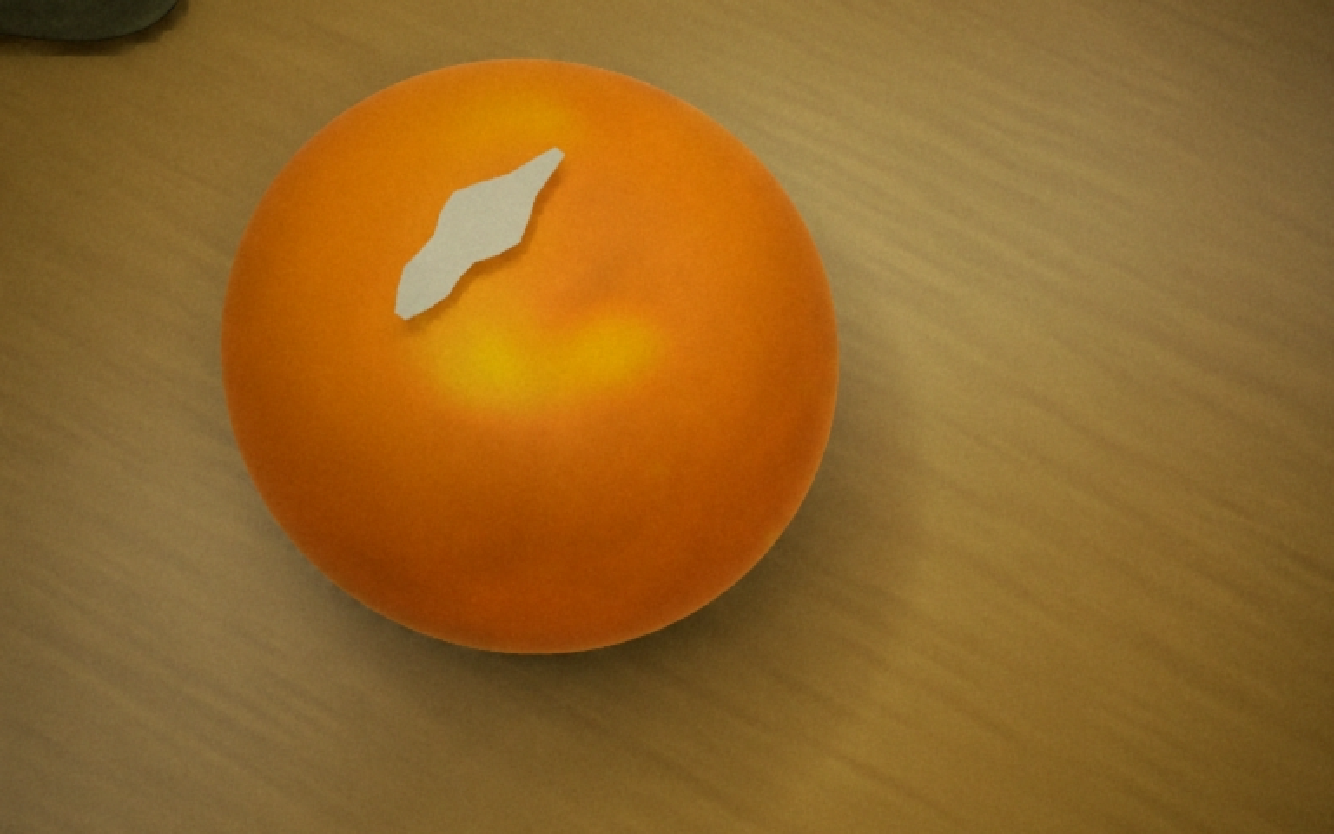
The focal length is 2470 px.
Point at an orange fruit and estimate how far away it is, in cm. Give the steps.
Pixel: (560, 291)
Edge pixels: (221, 356), (838, 356)
Size in pixels = 838 - 221 = 617 px
Actual size ≈ 7.2 cm
Distance from the camera = focal length × actual size / size in pixels = 2470 × 7.2 / 617 = 28.8 cm
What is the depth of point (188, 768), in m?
0.310
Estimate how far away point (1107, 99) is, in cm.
35.7
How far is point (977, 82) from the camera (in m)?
0.358
